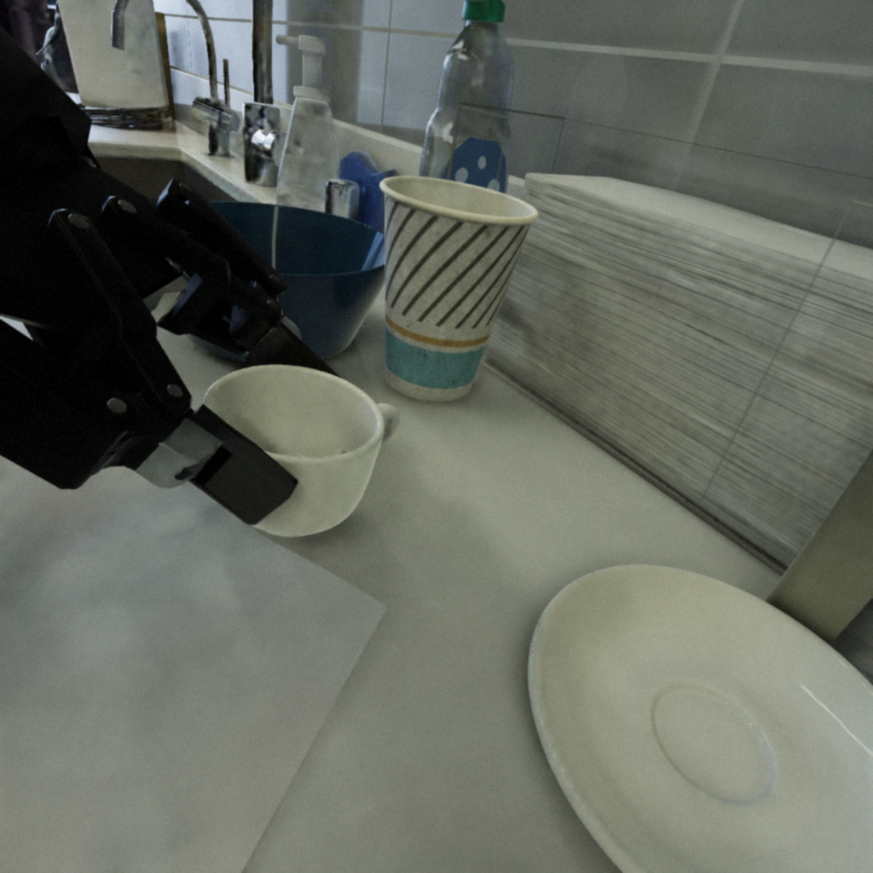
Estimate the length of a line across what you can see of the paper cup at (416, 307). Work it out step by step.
Physical size ≈ 13.2 cm
Edges: (387, 381), (465, 183)
Size in pixels = √((465 − 387)² + (381 − 183)²) = 213 px
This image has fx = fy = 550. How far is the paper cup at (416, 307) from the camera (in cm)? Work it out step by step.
Distance from the camera = focal length × physical size / size in pixels = 550 × 13.2 / 213 = 34.1 cm
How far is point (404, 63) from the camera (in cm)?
59.9
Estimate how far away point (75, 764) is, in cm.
14.8
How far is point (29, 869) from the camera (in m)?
0.129
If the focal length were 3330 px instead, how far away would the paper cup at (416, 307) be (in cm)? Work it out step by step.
Distance from the camera = focal length × physical size / size in pixels = 3330 × 13.2 / 213 = 206.4 cm
